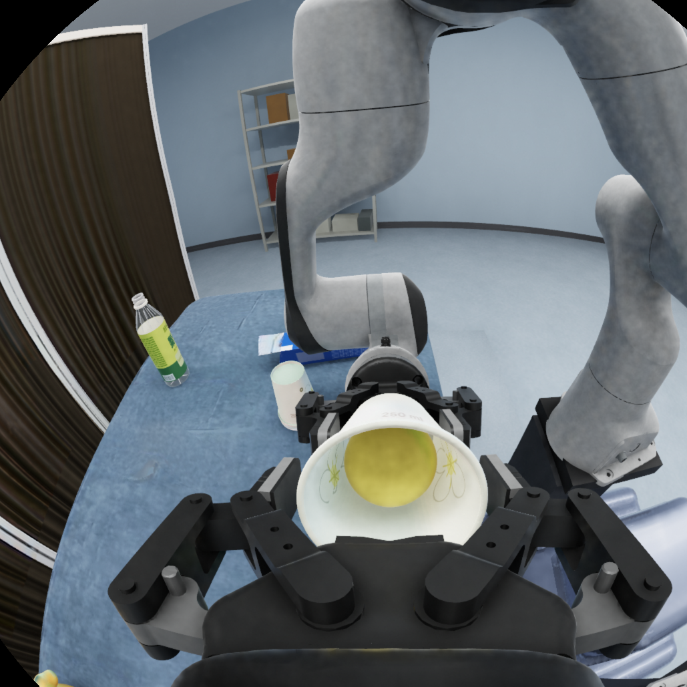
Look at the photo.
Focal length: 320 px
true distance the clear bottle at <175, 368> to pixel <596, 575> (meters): 0.697
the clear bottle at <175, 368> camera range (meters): 0.604
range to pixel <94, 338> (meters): 0.783
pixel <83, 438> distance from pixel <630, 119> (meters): 1.250
